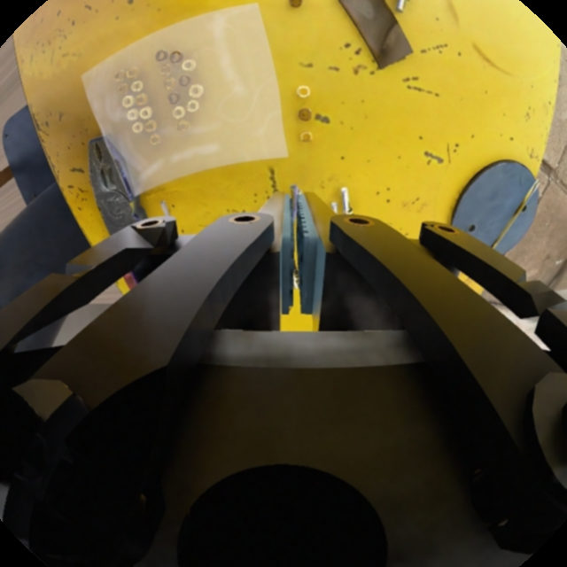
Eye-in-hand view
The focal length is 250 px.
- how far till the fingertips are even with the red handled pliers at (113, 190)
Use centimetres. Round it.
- The red handled pliers at (113, 190): 2 centimetres.
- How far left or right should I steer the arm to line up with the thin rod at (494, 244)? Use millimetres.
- Maybe 157 millimetres to the right.
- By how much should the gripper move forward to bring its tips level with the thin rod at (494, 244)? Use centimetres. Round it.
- About 3 centimetres along the axis.
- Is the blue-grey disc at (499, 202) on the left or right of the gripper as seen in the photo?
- Looks like right.
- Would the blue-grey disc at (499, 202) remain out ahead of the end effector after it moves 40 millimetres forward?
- no
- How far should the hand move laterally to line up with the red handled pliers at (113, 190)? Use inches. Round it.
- Estimate: 4 inches to the left.
